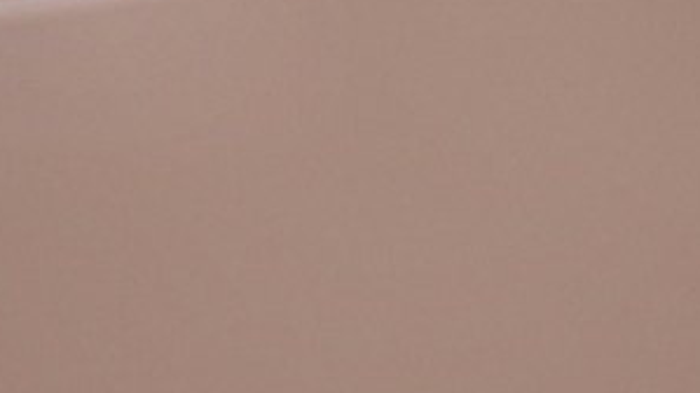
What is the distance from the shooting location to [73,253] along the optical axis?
1746 mm

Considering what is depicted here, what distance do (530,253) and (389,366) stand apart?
0.098 metres

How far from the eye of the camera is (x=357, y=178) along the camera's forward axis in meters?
1.781

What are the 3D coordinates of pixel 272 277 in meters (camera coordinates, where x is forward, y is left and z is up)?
(1.732, 0.036, -0.037)

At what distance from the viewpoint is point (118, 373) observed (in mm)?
1687

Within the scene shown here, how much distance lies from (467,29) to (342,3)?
65 millimetres

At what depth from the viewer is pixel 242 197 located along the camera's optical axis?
1773 millimetres

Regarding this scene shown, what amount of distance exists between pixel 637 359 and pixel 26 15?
382 millimetres

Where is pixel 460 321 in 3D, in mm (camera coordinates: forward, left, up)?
(1709, -50, -57)

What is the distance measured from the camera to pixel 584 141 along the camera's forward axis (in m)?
1.799

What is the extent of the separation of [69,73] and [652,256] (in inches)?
12.14

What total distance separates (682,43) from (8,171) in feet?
1.111

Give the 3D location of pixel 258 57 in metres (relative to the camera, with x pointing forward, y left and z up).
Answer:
(1.849, 0.045, 0.069)

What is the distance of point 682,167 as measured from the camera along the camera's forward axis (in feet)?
5.854

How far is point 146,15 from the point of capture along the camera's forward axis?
1.874 metres

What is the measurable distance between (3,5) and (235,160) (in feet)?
0.550

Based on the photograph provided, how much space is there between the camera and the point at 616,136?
180.1 cm

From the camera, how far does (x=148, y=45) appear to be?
1857 mm
